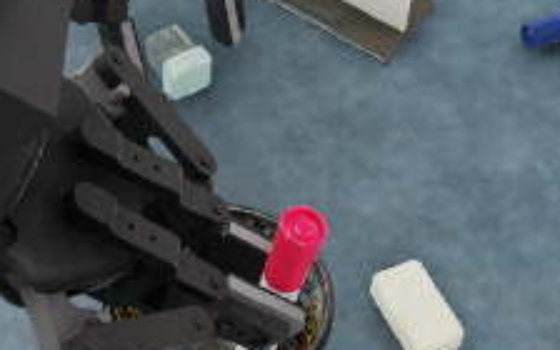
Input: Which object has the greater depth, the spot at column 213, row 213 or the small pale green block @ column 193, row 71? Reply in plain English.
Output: the small pale green block @ column 193, row 71
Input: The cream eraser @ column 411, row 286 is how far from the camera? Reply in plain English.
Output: The camera is 58.0 cm from the cream eraser @ column 411, row 286.
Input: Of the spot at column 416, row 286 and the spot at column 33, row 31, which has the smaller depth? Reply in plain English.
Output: It looks like the spot at column 33, row 31 is nearer.
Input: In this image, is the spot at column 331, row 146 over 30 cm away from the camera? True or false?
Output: True
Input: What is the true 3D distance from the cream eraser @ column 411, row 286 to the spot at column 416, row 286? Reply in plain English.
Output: approx 0.2 cm
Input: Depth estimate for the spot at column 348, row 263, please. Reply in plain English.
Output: 60.5 cm from the camera.
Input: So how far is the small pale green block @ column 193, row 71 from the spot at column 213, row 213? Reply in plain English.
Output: roughly 23.8 cm
